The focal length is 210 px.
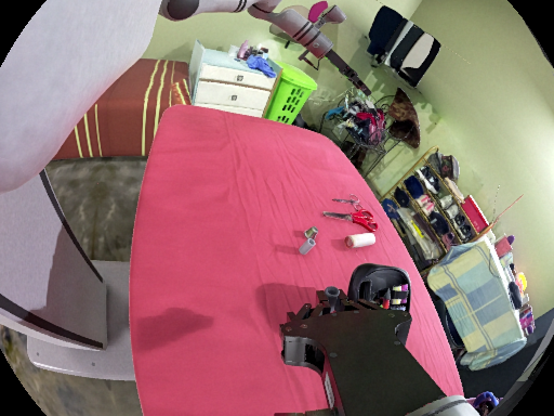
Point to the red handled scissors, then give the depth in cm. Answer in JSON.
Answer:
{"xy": [358, 217], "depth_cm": 39.9}

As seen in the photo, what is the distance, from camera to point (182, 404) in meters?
0.119

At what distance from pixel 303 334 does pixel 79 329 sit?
478mm

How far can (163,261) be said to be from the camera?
206 millimetres

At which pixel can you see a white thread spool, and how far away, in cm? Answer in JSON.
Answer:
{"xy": [368, 237], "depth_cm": 34.5}

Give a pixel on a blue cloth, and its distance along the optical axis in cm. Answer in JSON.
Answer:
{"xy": [253, 60], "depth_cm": 133.8}

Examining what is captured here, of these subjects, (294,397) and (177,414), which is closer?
(177,414)

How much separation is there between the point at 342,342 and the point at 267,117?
1.859m

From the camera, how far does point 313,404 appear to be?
0.158 m

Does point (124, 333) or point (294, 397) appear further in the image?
point (124, 333)

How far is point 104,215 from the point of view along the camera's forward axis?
2.848 feet

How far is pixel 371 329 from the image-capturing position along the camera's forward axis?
0.104 meters

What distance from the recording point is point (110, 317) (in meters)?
0.444

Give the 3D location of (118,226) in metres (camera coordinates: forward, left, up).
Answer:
(0.877, 0.806, -0.096)

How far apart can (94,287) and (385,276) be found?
64.9 cm

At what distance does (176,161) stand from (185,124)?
0.427 ft

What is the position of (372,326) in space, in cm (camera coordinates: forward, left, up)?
(10.7, -5.8, -7.2)

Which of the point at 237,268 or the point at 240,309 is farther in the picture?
the point at 237,268

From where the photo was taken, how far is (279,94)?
1572 mm

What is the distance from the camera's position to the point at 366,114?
1.740 metres
